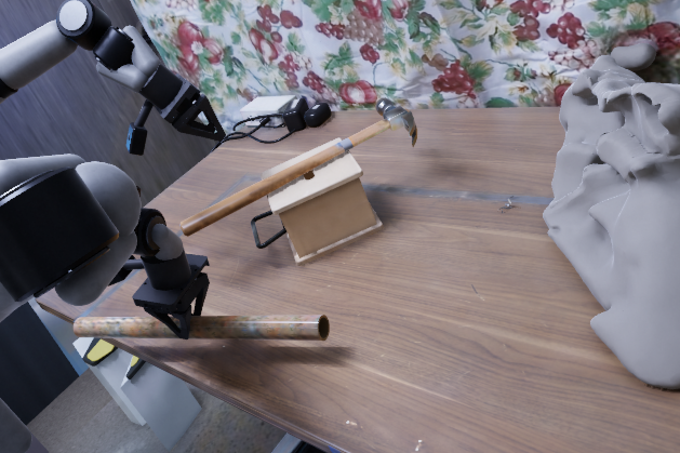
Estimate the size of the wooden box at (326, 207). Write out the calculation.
Real span ≈ 13.5 cm
Edges: (284, 227), (364, 190)
Span in pixels = sqrt((364 - 284)^2 + (227 - 190)^2) = 88 px
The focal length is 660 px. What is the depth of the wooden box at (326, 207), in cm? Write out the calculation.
Depth = focal length * real span / span in pixels = 660 * 13.5 / 88 = 101.2 cm
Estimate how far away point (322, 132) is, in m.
1.434
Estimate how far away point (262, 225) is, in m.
1.211
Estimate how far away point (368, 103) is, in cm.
142.9
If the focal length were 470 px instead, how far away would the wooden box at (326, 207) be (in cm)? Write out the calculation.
Depth = focal length * real span / span in pixels = 470 * 13.5 / 88 = 72.1 cm
